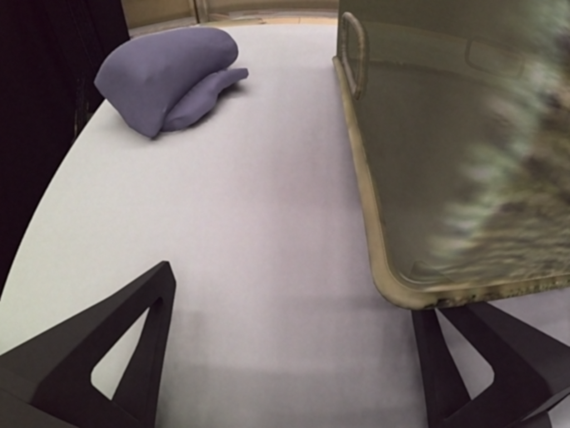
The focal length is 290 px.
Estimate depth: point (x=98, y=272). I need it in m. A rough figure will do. 0.13
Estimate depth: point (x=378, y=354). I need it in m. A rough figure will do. 0.11
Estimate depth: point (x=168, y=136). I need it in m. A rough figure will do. 0.19
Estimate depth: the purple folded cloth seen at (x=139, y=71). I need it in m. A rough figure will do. 0.16
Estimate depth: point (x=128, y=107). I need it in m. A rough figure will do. 0.18
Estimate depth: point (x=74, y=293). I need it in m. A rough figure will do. 0.13
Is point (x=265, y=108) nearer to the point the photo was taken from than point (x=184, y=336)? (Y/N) N
